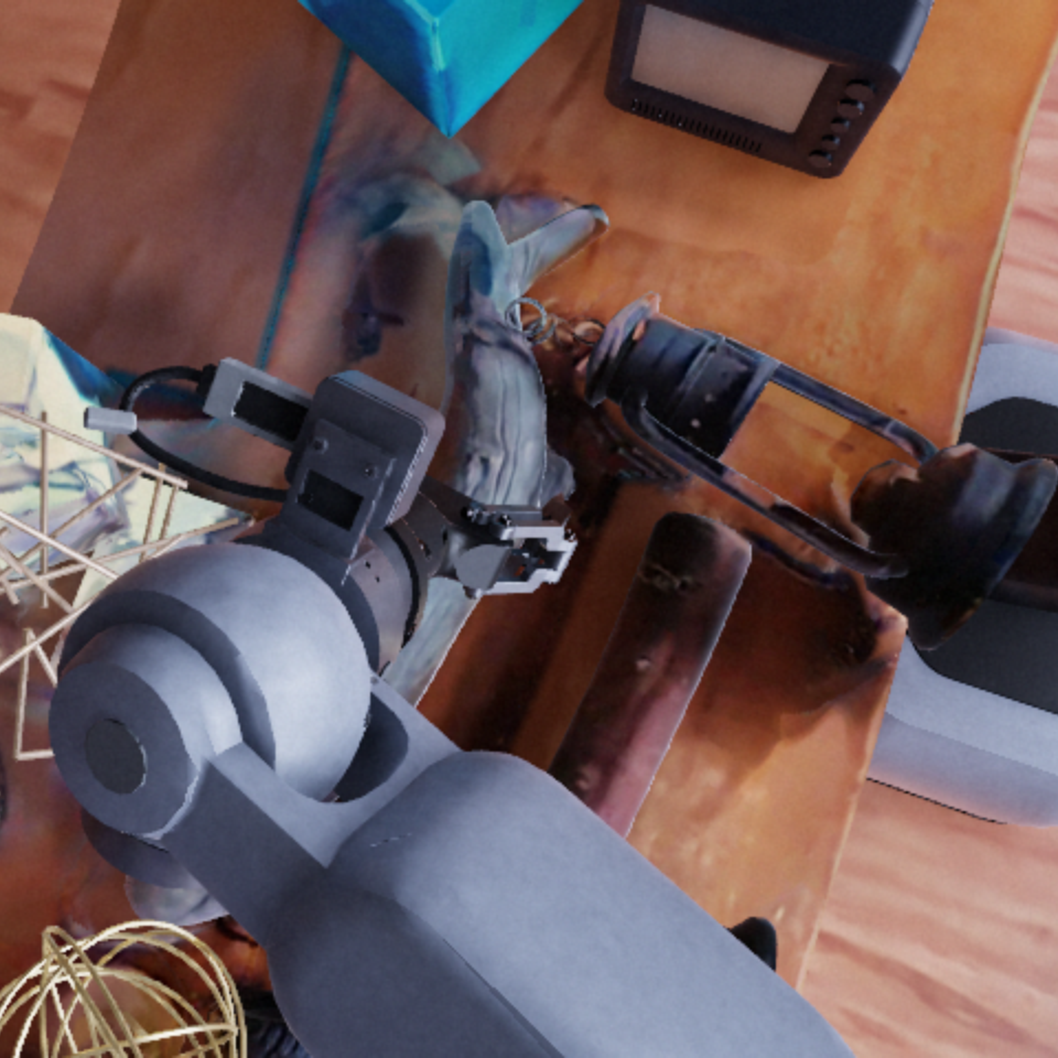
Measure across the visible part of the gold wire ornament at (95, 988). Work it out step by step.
Physical size ~ 13.1 cm
Edge pixels: (2, 988), (235, 988)
Size in pixels = 235 - 2 = 233 px
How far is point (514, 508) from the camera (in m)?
0.550
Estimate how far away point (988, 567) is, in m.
0.699
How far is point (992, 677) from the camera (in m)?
1.243
